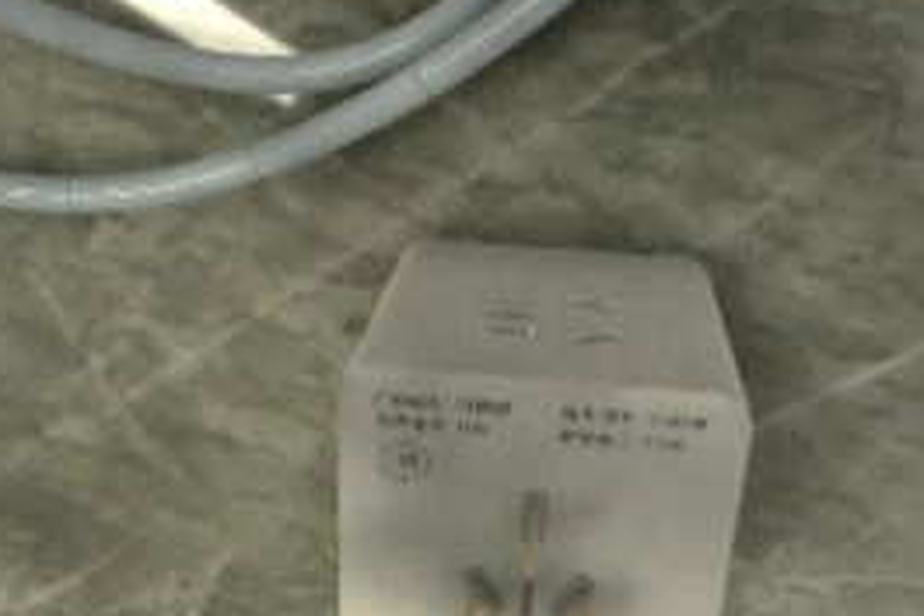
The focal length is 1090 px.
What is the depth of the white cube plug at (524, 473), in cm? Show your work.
Physical size ≈ 5.9 cm
Edge pixels: (340, 456), (741, 495)
Size in the image = sqrt((741 - 340)^2 + (495 - 456)^2) = 403 px
Distance = focal length * physical size / size in the image = 1090 * 5.9 / 403 = 16.0 cm
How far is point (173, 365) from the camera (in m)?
0.225
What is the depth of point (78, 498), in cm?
24.1
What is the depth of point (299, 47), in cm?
19.6
